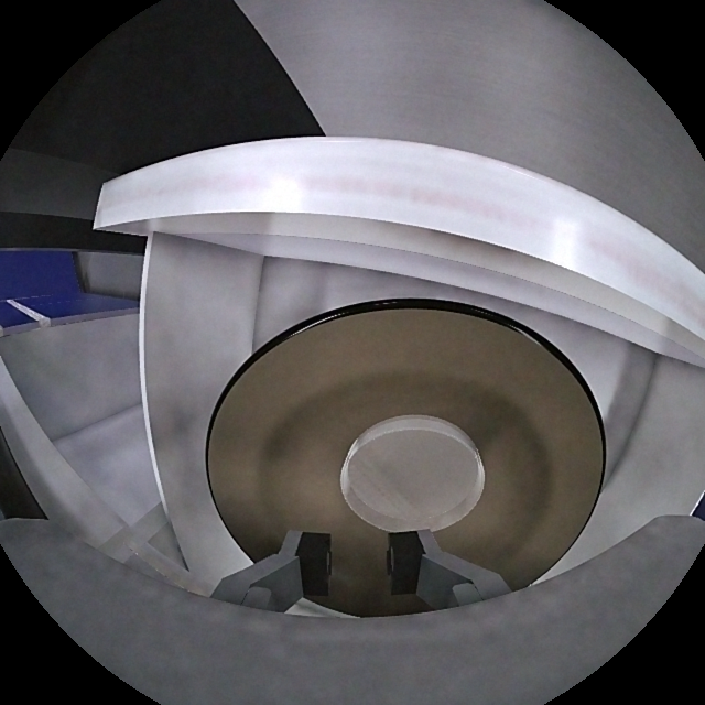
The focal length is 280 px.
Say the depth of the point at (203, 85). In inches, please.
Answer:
3.3in
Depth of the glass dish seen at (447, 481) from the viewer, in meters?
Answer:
0.133m
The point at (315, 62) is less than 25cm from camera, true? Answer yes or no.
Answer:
No
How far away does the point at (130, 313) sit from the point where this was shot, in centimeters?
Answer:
68.3cm
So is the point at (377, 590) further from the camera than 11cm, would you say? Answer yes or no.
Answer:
Yes
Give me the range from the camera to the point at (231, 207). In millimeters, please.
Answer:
60mm
